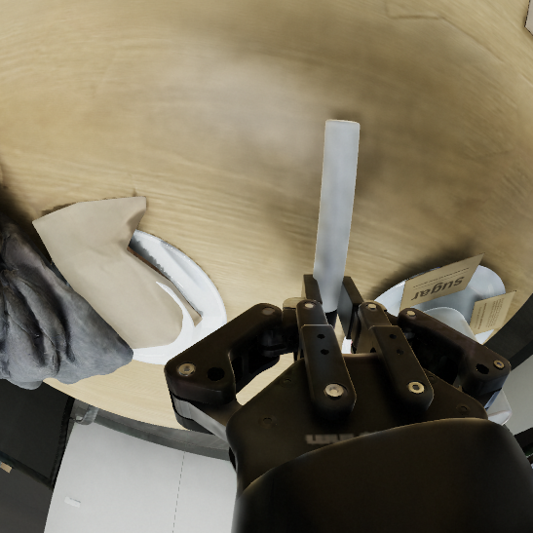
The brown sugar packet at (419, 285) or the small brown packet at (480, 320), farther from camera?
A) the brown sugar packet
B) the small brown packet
B
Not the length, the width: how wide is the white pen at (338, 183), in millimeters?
16 mm
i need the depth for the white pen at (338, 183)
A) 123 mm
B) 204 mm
A
